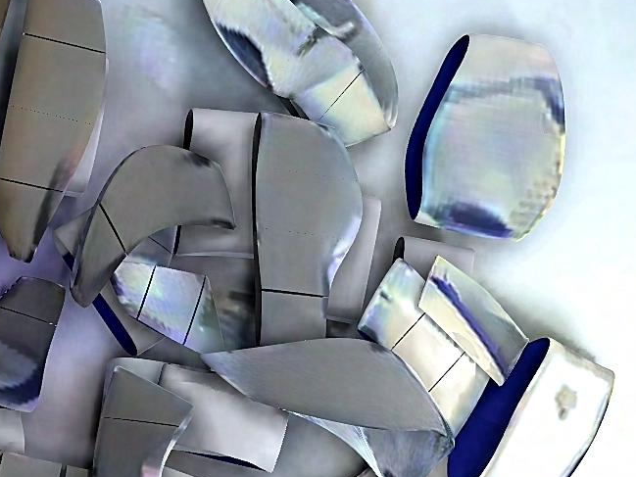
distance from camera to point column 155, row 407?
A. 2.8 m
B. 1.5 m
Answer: B.
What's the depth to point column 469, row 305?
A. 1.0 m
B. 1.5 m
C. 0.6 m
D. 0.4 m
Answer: B.
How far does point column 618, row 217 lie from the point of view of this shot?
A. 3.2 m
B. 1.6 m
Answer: B.
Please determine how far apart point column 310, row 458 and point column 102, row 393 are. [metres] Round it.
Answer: 0.1 m
